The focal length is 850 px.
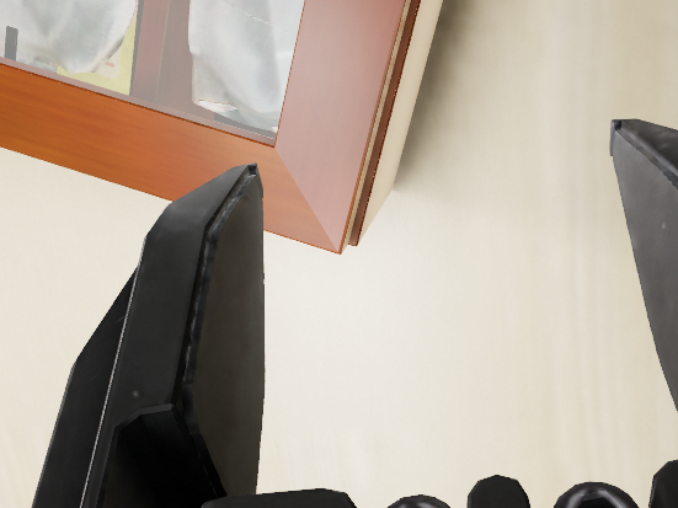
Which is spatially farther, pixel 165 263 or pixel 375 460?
pixel 375 460

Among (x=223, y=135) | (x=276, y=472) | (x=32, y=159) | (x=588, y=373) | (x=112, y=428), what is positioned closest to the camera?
(x=112, y=428)

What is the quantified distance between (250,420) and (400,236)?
0.546ft

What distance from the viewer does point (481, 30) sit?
236 millimetres

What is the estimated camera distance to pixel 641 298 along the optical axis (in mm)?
253

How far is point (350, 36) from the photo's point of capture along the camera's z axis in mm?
187

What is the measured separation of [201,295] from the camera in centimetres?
8.9

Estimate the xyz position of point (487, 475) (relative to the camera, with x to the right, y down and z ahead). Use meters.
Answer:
(0.050, 0.075, 0.288)

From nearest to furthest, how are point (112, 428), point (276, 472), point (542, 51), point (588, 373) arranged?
point (112, 428) → point (542, 51) → point (588, 373) → point (276, 472)

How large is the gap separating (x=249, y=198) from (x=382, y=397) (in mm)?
183

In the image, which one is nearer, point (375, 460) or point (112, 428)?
point (112, 428)

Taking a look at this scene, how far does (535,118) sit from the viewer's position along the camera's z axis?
0.241 meters

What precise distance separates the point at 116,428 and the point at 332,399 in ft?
0.717

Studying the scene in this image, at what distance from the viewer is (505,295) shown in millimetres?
263

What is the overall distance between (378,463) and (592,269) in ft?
0.334

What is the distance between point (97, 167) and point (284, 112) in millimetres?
52

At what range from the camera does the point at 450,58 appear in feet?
0.791

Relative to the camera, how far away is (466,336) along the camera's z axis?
0.890 ft

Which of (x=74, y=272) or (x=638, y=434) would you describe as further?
(x=74, y=272)

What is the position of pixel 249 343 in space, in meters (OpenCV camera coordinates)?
(-0.011, 0.011, 0.106)

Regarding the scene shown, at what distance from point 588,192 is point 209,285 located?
0.179 m

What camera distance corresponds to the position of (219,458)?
0.087 m

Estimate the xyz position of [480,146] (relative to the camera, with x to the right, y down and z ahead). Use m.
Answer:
(0.042, -0.031, 0.248)
